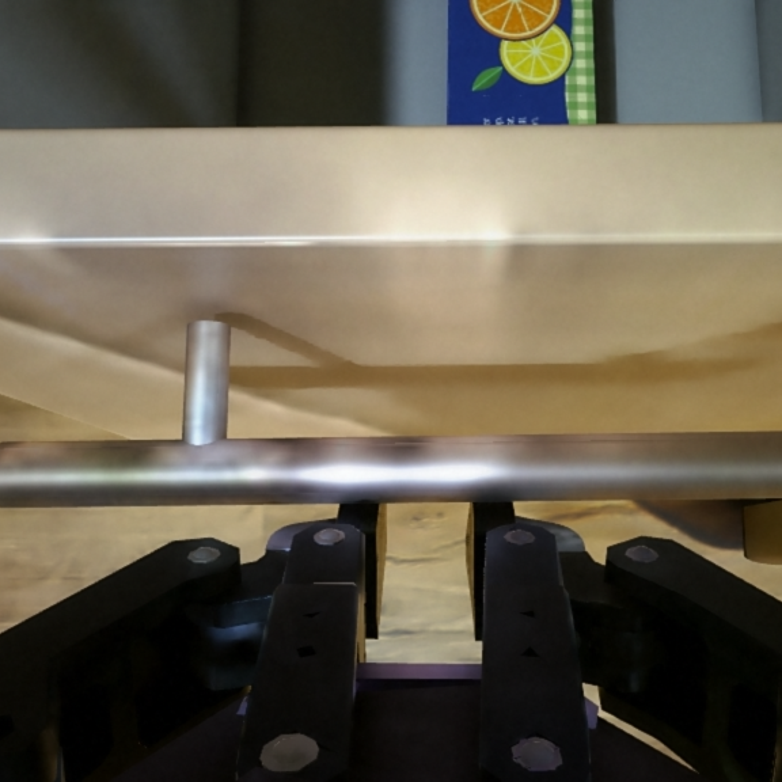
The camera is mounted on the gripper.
what in-plane offset gets the end effector aligned with point (7, 348) in the wrist cam view
Measure in metres.
left: 0.094, up: 0.027
How far forward of the tool tip is point (7, 348), along the tool axis, in metres? Number only.
0.020
Can you tell me the distance from the gripper's fingers to point (683, 71), in metres? Number only.
0.304
How far ahead, along the approach direction, is point (546, 402) from the gripper fingers, in metres? Number only.
0.092
Please check if the fingers are aligned to point (546, 402) within 0.02 meters. Return a boolean.
false
